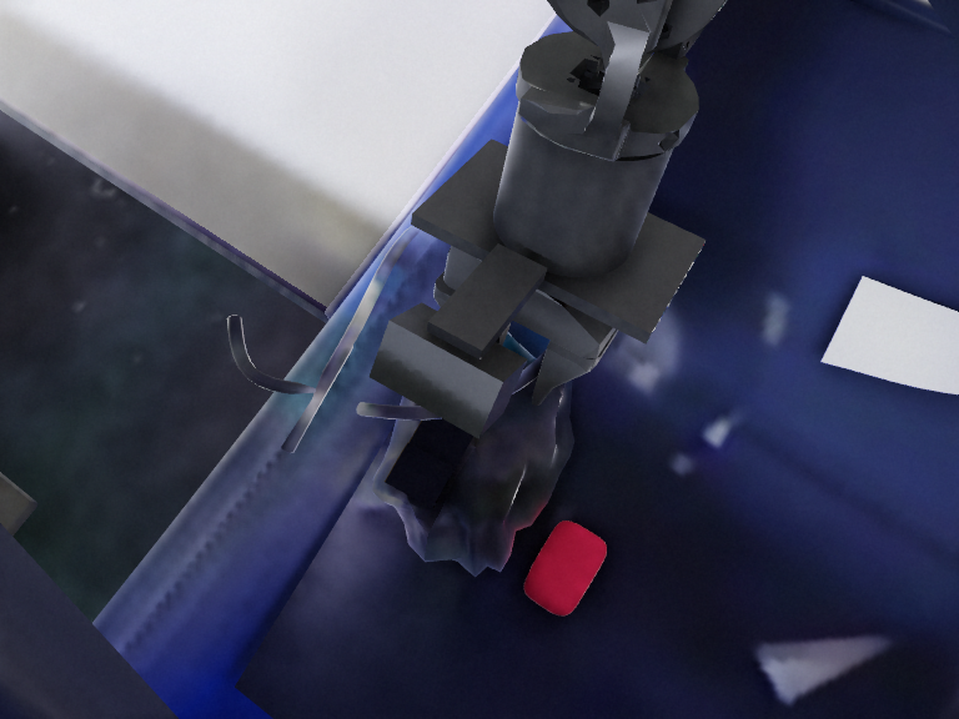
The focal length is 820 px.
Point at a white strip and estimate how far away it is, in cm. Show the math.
Location: (898, 350)
Opposite edges: (888, 380), (912, 294)
Apparent span = √((912 − 888)² + (380 − 294)²) = 89 px
True span ≈ 4.4 cm
Depth = focal length × true span / apparent span = 820 × 4.4 / 89 = 40.5 cm
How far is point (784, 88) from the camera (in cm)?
43.9
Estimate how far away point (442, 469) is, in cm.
41.5
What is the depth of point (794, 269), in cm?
42.7
